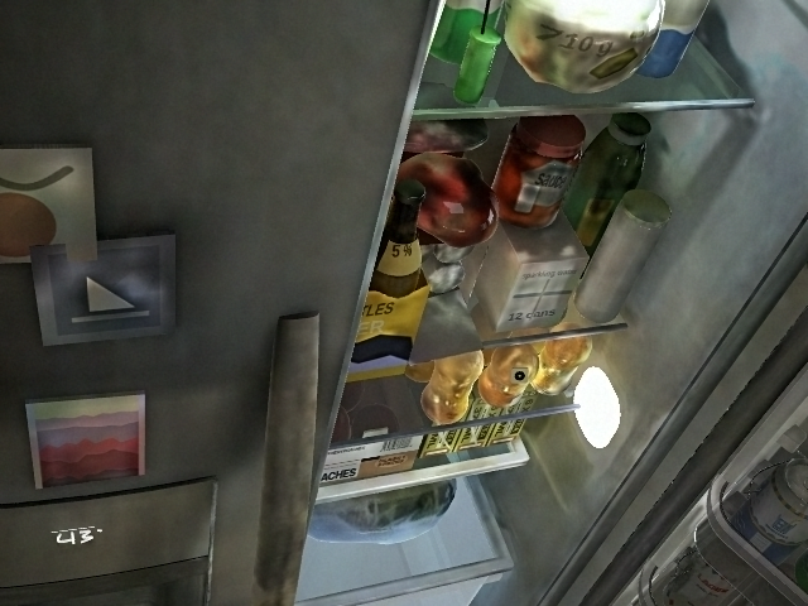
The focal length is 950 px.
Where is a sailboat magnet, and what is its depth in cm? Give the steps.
Pixel: (106, 309)
Endpoints: (35, 294), (175, 281)
Apparent size = sqrt((175 - 35)^2 + (294 - 281)^2) = 141 px
Actual size ≈ 6.8 cm
Distance from the camera = focal length * actual size / apparent size = 950 * 6.8 / 141 = 45.8 cm
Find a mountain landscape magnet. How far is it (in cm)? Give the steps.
Pixel: (112, 432)
Endpoints: (30, 444), (145, 435)
Apparent size = sqrt((145 - 30)^2 + (444 - 435)^2) = 115 px
Actual size ≈ 6.5 cm
Distance from the camera = focal length * actual size / apparent size = 950 * 6.5 / 115 = 53.7 cm
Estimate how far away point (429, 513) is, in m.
1.429
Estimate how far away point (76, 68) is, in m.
0.384
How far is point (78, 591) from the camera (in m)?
0.713
